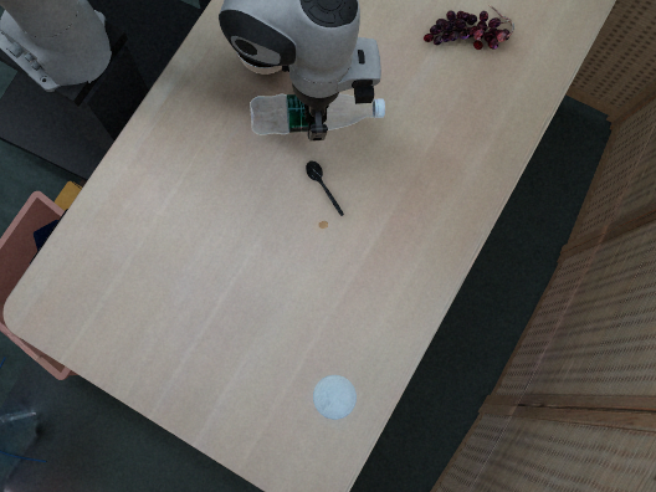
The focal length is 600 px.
- the point at 640,117 to the point at 103,44 depth separation (cm): 67.1
- less depth (the point at 560,50 vs the point at 229,401): point at 229,401
- depth to the point at 51,347 (cm): 103.8
- viewer distance to the point at 271,149 (cm): 114.6
- the point at 199,116 observed depth (cm): 115.3
